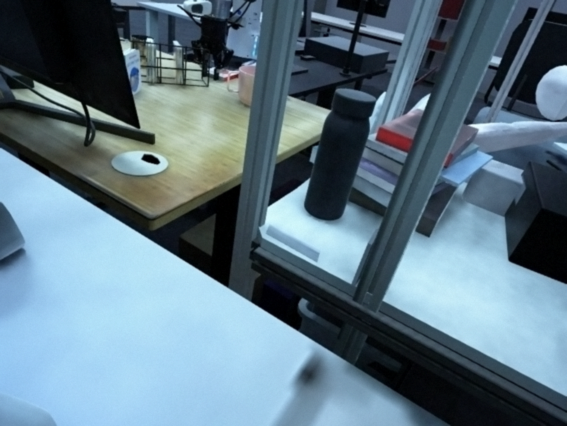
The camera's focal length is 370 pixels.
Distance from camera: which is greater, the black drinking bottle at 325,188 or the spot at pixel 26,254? In terms of distance to the camera, between the black drinking bottle at 325,188 and the spot at pixel 26,254 the larger belongs to the black drinking bottle at 325,188.
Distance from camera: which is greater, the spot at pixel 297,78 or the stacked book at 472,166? In terms of distance to the camera, between the spot at pixel 297,78 and the stacked book at 472,166 the larger belongs to the spot at pixel 297,78.
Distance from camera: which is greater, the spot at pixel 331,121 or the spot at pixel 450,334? In terms of distance to the camera, between the spot at pixel 331,121 and the spot at pixel 450,334 the larger belongs to the spot at pixel 331,121.
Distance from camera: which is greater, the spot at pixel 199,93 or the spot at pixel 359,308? In terms of distance to the camera, between the spot at pixel 199,93 and the spot at pixel 359,308 the larger belongs to the spot at pixel 199,93.
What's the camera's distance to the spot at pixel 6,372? The estimated depth of the spot at pixel 6,372 from the camera is 0.233 m.
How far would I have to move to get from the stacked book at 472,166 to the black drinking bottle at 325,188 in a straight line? The Euclidean distance from the stacked book at 472,166 to the black drinking bottle at 325,188 measures 0.307 m.
